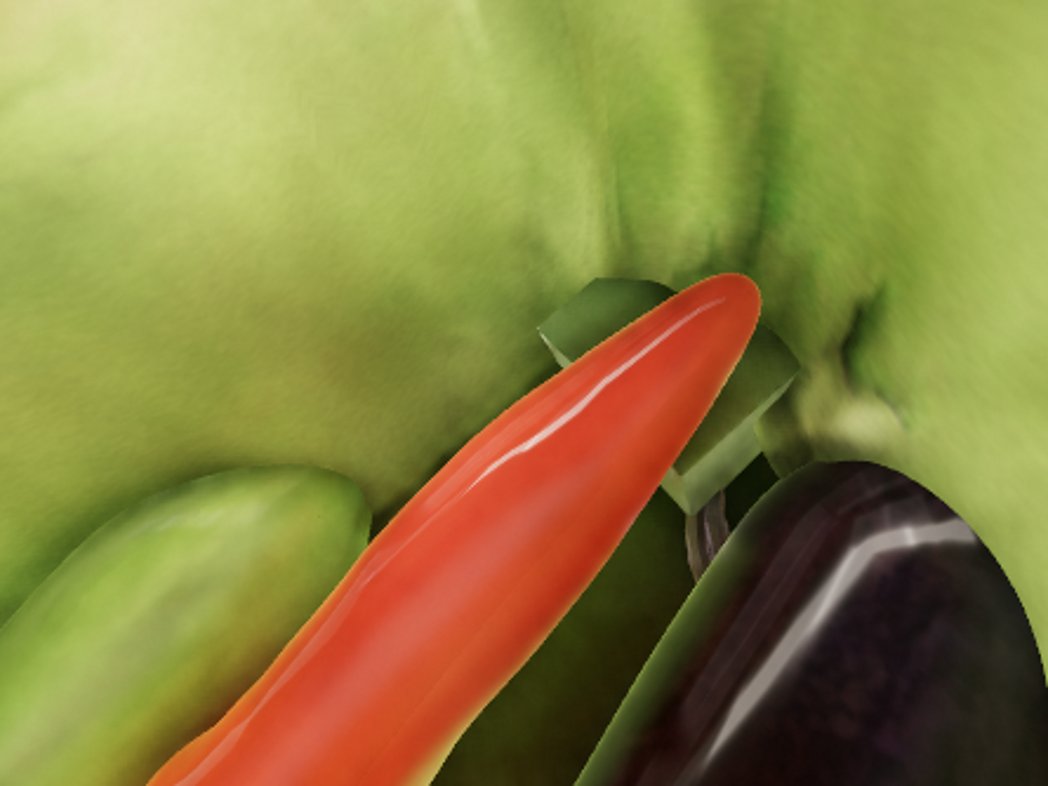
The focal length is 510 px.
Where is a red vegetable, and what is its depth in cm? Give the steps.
Position in the image: (392, 718)
Opposite edges: (398, 514), (538, 645)
Size in pixels = sqrt((538 - 398)**2 + (645 - 514)**2) = 192 px
Real size ~ 2.3 cm
Depth = focal length * real size / size in pixels = 510 * 2.3 / 192 = 6.1 cm
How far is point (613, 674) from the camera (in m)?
0.09
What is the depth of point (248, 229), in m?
0.07
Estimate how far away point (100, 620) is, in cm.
7.6
